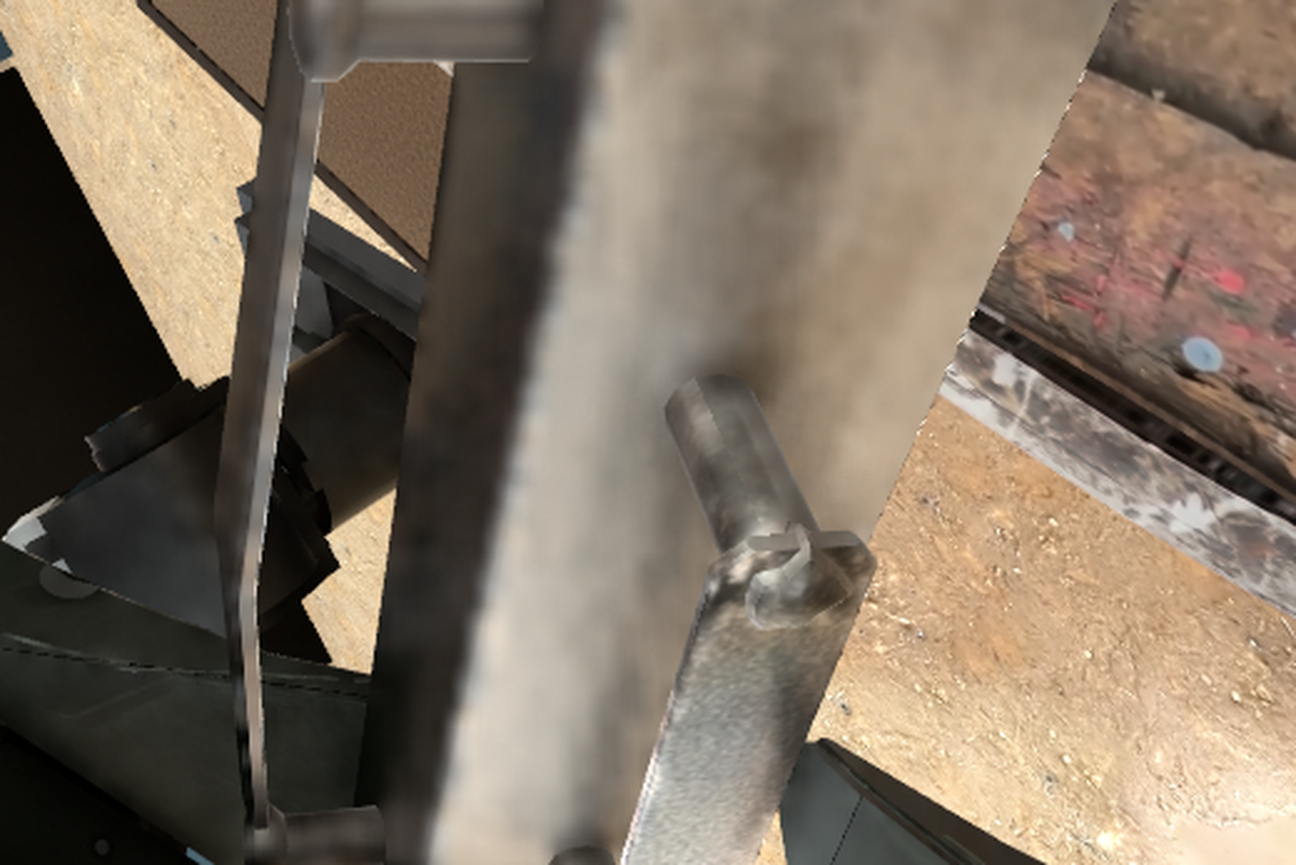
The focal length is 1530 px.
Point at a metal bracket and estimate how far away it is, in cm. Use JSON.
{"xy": [691, 168], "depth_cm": 12.1}
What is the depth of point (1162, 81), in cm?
30.1
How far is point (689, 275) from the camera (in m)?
0.13
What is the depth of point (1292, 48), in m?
0.28
